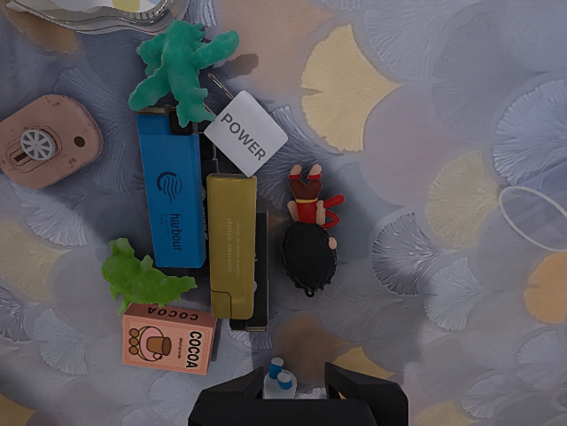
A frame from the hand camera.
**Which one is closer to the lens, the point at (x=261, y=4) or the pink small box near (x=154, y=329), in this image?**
The point at (x=261, y=4).

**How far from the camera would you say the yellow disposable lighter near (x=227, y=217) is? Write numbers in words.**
One hundred thirty-six millimetres.

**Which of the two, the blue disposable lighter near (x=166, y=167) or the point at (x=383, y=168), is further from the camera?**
The point at (x=383, y=168).

